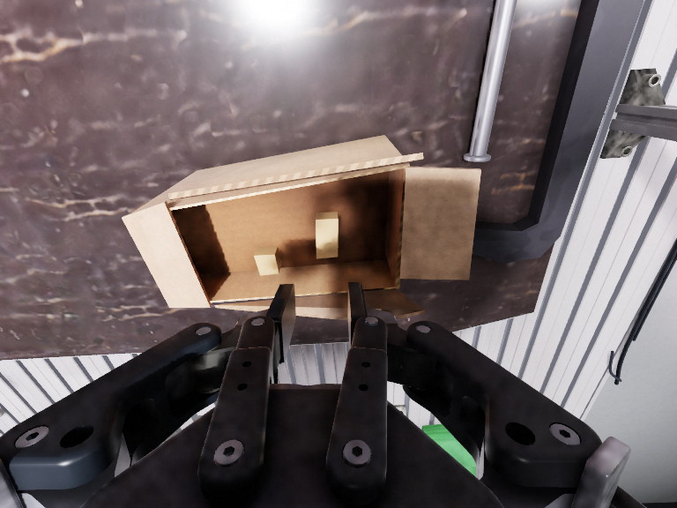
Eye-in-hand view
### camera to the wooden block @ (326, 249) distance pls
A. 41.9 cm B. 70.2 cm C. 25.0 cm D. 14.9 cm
C

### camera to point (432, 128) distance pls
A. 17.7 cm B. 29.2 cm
B

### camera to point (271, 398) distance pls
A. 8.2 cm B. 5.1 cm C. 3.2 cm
A

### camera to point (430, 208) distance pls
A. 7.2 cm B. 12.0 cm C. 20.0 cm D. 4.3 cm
C

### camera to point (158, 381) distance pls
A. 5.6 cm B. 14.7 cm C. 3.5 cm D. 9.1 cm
D

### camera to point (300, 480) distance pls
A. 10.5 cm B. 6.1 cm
B

